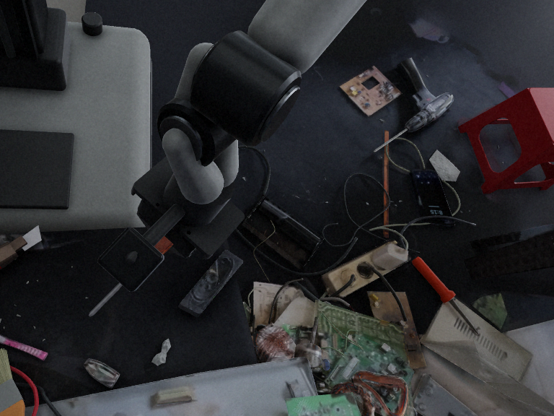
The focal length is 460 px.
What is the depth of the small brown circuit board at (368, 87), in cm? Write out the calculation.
True size ≈ 11.6 cm
Endpoints: (359, 74), (382, 107)
Size in the image = √((382 - 359)² + (107 - 74)²) = 40 px
Distance from the camera = focal length × true size / size in the image = 460 × 11.6 / 40 = 133.4 cm
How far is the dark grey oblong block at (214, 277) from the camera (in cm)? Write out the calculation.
True size ≈ 9.0 cm
Endpoints: (187, 311), (234, 254)
Size in the image = √((234 - 187)² + (311 - 254)²) = 74 px
Distance from the camera = focal length × true size / size in the image = 460 × 9.0 / 74 = 55.9 cm
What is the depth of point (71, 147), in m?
0.82
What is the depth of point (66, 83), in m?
0.87
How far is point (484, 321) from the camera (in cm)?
108.3
